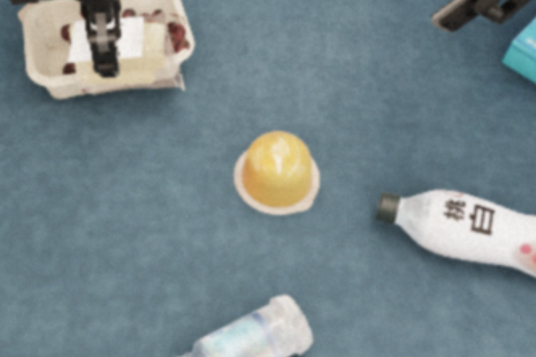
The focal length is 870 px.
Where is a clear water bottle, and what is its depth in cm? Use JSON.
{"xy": [267, 338], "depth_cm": 77.8}
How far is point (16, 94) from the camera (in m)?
1.005
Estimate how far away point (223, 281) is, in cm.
86.5
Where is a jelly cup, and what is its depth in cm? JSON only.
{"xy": [260, 168], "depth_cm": 88.7}
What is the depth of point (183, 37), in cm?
96.9
